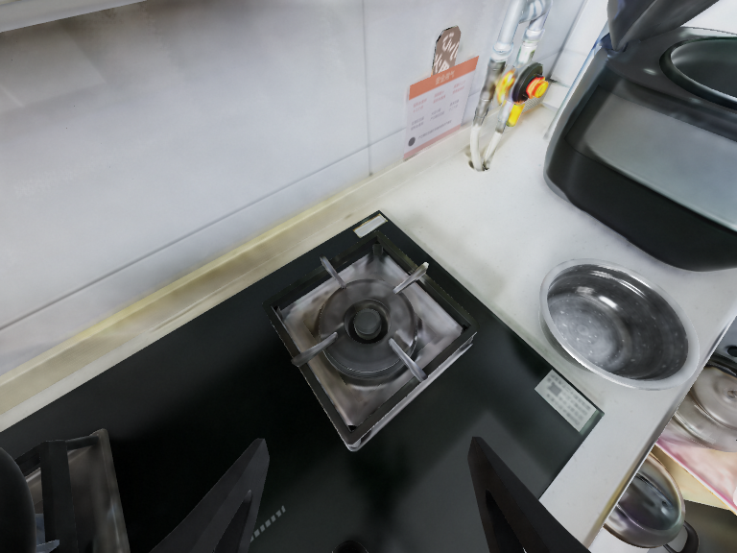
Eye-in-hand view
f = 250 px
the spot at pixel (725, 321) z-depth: 15 inches
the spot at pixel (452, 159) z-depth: 23 inches
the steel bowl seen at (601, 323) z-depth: 15 inches
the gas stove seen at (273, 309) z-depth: 13 inches
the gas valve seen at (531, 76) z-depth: 17 inches
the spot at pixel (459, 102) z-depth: 20 inches
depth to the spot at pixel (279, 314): 14 inches
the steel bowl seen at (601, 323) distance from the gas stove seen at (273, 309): 19 inches
